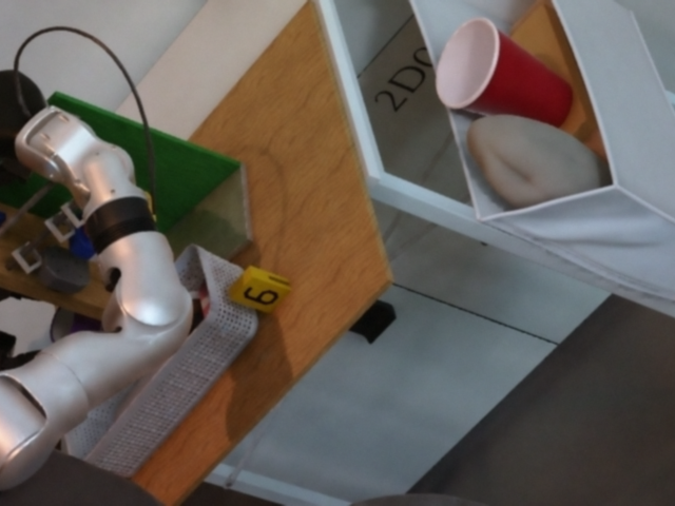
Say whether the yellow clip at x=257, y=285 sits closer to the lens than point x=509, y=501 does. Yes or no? yes
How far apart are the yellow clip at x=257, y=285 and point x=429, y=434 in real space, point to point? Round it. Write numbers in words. one hundred centimetres
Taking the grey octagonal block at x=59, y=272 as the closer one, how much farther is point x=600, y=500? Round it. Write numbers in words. sixty-five centimetres
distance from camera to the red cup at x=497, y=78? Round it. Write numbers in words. two hundred sixty-four centimetres
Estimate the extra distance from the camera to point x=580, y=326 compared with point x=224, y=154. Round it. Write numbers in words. seventy centimetres
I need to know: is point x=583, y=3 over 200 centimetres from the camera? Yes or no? yes
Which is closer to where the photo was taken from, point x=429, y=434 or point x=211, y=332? point x=211, y=332
